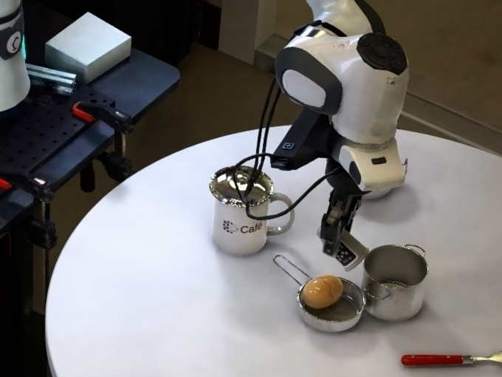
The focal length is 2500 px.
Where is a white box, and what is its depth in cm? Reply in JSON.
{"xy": [74, 49], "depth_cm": 391.6}
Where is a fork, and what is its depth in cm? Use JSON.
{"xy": [424, 360], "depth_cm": 352.4}
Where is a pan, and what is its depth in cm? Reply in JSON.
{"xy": [346, 303], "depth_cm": 362.2}
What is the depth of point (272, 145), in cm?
389.0
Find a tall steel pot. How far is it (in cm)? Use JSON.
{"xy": [393, 299], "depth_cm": 356.7}
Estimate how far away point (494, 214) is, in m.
3.787
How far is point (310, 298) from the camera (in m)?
3.582
